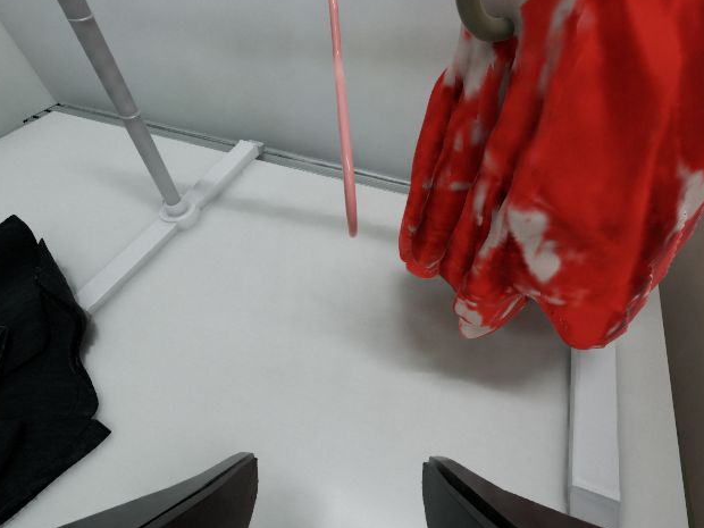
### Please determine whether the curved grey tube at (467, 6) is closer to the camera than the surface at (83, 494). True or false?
true

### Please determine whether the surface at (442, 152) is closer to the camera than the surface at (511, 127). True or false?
false

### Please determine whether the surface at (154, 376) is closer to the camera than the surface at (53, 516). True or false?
false

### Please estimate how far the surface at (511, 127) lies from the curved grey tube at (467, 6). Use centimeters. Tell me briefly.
Roughly 4.9 cm.

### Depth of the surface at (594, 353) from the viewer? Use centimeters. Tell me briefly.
Close to 32.9 cm.

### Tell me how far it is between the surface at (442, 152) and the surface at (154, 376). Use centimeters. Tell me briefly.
approx 34.4 cm

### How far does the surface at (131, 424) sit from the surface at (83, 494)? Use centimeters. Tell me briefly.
Best guess: 5.7 cm.

